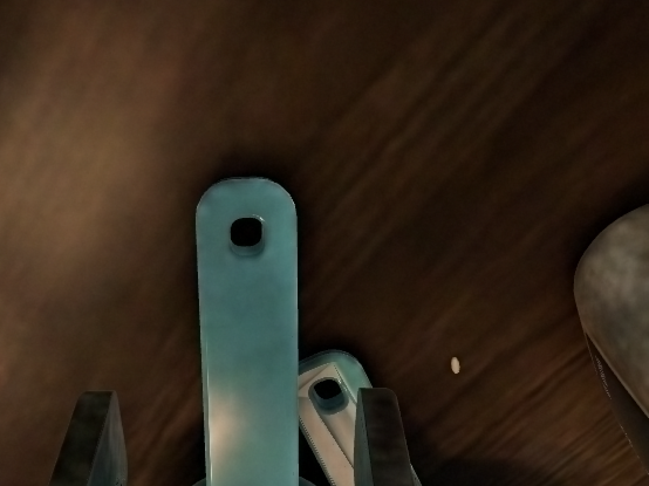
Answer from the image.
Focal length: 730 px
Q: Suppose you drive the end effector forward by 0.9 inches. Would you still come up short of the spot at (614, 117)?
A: yes
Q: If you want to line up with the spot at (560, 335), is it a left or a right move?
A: For the spot at (560, 335), it's right.
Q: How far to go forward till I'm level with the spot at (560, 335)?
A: About 56 millimeters, forward only.
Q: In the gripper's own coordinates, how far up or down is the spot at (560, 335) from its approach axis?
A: Move the gripper 16 millimeters down.
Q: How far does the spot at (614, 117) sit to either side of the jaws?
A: 78 millimeters right, approximately.
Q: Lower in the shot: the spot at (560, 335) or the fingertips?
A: The fingertips are lower in the shot.
